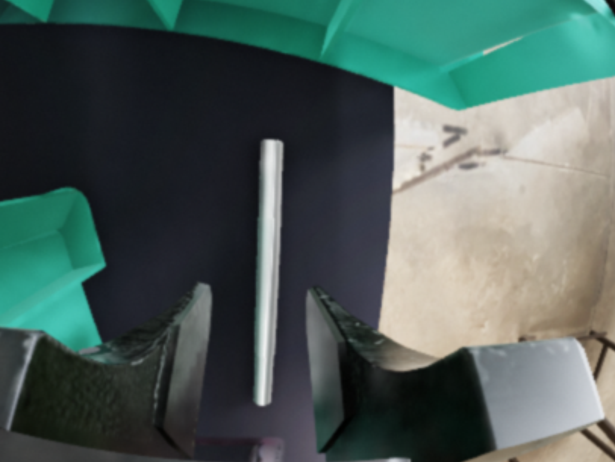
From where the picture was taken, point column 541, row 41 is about 4.0 inches away.
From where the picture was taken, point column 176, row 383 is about 3.4 inches away.
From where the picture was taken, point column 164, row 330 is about 3.5 inches away.
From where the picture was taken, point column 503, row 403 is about 1.3 inches away.
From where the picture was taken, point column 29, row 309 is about 3.9 inches away.
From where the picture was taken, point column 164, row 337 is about 3.3 inches away.
